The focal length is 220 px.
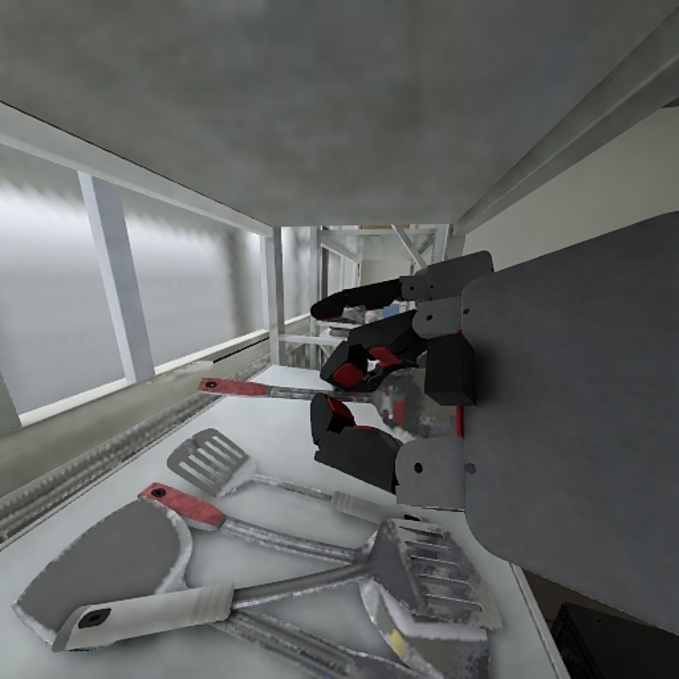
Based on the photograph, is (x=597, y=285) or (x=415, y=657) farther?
(x=415, y=657)

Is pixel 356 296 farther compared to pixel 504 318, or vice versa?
pixel 356 296

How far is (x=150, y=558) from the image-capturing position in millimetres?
202

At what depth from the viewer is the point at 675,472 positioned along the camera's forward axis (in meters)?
0.078

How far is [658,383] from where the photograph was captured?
91mm

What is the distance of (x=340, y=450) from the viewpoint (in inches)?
7.57

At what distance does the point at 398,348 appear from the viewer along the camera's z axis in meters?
0.222

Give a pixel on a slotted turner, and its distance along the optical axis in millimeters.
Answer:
(94, 618), 158 millimeters

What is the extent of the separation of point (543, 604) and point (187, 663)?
1.402 meters

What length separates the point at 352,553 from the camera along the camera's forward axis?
0.664 feet

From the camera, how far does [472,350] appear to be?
0.149 metres

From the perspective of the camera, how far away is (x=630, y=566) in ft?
0.248

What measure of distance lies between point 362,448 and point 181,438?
34.7 cm

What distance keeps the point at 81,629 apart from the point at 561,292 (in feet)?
1.265

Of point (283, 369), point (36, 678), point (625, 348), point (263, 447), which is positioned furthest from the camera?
point (283, 369)

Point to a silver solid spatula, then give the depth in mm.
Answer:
(137, 533), 213 mm

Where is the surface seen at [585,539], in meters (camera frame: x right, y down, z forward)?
(0.095, 0.077, 0.084)

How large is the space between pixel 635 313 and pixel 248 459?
40.1 cm

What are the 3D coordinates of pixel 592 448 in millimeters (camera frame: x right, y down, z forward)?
(109, 47, 94)
